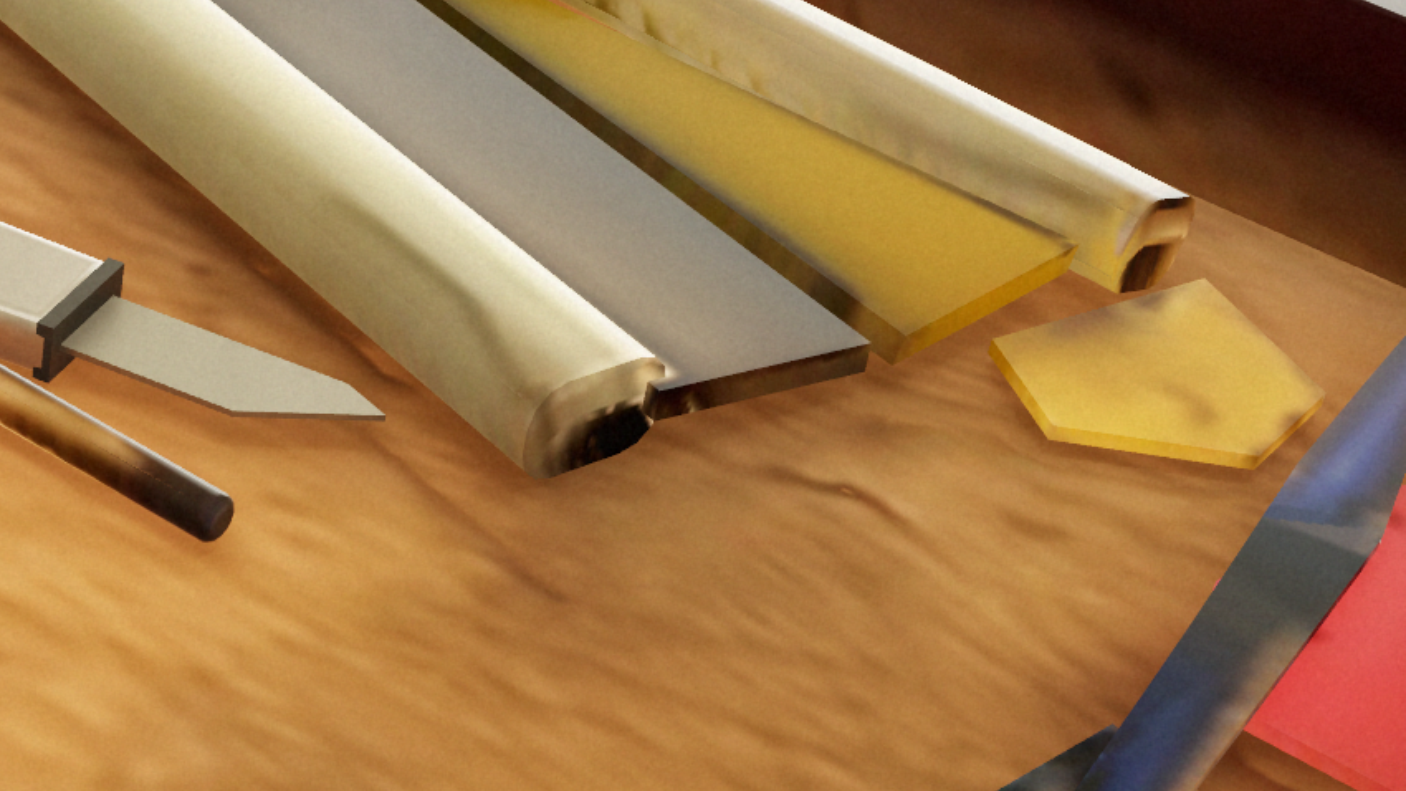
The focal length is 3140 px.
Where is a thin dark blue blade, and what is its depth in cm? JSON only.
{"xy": [1205, 697], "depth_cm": 31.7}
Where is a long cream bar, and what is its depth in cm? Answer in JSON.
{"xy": [563, 308], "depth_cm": 34.6}
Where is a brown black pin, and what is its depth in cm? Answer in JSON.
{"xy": [109, 469], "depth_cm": 32.4}
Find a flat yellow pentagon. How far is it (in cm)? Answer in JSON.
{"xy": [1084, 386], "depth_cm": 37.0}
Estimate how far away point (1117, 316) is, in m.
0.39
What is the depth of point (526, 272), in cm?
35.1
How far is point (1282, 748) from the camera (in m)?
0.32
